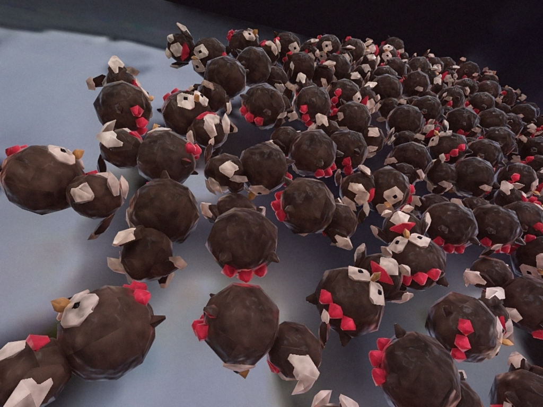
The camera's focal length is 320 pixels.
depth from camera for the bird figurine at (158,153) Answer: 11.3 centimetres.
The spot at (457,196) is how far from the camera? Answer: 19.4 centimetres.
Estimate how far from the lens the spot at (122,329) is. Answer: 7.2 centimetres.
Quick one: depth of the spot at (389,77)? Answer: 22.4 centimetres.
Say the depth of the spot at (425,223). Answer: 13.4 centimetres.
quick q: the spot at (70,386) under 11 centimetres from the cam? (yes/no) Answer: Yes.
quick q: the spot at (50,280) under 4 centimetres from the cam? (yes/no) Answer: No.
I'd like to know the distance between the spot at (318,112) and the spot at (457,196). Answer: 9.9 centimetres.
